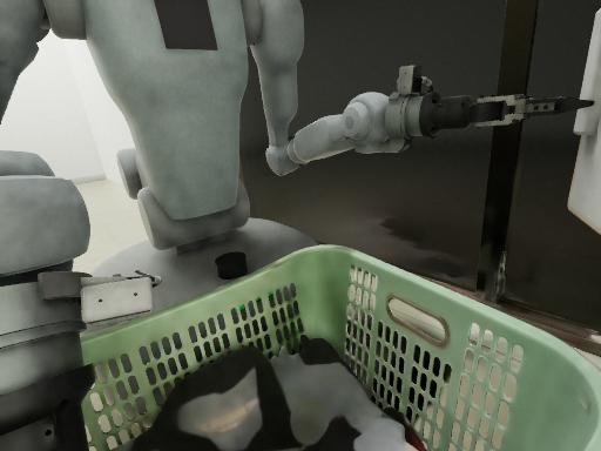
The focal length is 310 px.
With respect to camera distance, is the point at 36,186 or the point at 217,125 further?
the point at 217,125

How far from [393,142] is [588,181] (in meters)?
0.267

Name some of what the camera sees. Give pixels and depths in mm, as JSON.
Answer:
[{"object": "green laundry basket", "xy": [533, 422], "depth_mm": 292}]

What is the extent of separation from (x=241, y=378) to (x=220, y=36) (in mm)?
537

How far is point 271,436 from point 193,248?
1.392ft

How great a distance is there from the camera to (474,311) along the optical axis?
13.13 inches

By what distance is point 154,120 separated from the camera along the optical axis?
0.490m

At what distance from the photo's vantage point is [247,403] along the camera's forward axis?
468 millimetres

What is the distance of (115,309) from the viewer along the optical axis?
19.9 cm

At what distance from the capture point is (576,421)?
0.244m

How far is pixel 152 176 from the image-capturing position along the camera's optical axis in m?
0.565

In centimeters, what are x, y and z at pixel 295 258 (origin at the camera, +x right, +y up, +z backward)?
(-0.9, -5.7, -51.8)

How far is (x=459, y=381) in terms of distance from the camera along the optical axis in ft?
1.178

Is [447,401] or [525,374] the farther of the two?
[447,401]

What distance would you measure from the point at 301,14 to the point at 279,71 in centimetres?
11.2

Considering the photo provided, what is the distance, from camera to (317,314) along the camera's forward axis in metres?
0.548

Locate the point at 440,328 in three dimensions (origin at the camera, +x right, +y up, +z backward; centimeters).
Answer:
(36.2, -26.5, -78.7)

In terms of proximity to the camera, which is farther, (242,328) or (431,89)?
(431,89)
